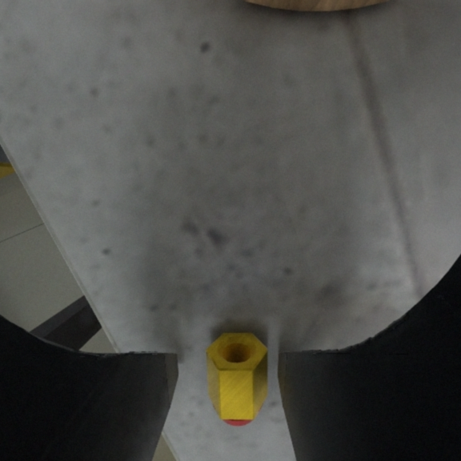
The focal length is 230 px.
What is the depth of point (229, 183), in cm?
9.1
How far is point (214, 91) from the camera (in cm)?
8.5
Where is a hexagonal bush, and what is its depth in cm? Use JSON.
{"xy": [246, 371], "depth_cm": 8.2}
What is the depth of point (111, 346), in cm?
101.3
